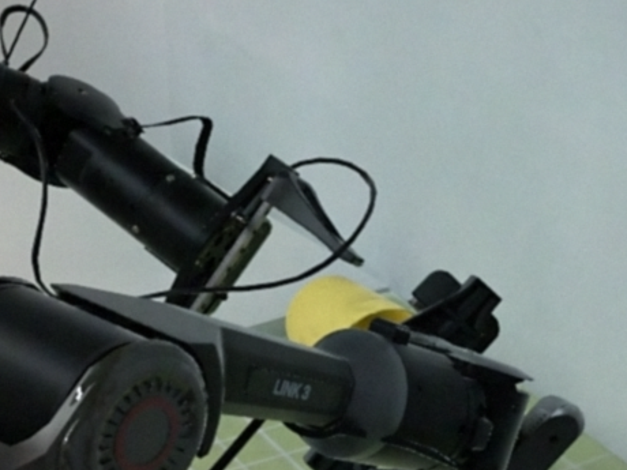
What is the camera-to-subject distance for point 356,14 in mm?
1657

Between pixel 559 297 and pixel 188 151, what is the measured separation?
0.869 metres

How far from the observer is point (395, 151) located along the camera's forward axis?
1.635 meters

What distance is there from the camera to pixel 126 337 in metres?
0.554

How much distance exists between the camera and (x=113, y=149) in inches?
42.89

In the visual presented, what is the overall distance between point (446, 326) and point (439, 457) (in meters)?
0.228

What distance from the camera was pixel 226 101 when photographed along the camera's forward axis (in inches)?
79.42

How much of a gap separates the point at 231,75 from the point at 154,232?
939 mm

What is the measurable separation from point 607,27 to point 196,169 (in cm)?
37.8

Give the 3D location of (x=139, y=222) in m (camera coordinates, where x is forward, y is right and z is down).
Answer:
(1.076, -0.114, -0.008)

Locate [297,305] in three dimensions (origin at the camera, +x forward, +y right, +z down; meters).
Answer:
(1.033, -0.010, 0.045)

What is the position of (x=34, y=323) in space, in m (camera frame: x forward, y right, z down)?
(0.565, -0.096, 0.031)

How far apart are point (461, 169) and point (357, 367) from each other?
855 millimetres

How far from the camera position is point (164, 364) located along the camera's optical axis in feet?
1.789

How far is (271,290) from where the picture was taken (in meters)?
1.695

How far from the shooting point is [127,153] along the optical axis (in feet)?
3.567

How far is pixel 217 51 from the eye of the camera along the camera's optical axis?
6.609ft

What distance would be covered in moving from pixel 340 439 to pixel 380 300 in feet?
1.033
